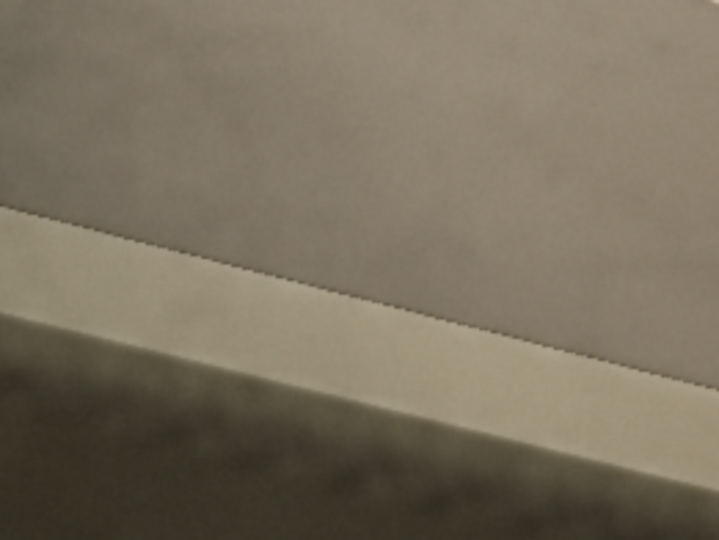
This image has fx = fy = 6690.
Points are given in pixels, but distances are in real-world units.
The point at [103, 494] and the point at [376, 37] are 6.7 in apart.
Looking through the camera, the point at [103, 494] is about 11.0 in away.
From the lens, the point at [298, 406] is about 11.2 in away.
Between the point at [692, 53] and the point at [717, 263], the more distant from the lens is the point at [692, 53].
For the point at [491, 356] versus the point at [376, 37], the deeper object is the point at [376, 37].
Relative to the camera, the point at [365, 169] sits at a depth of 14.8 in.
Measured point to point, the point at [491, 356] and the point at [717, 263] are 3.0 in apart.
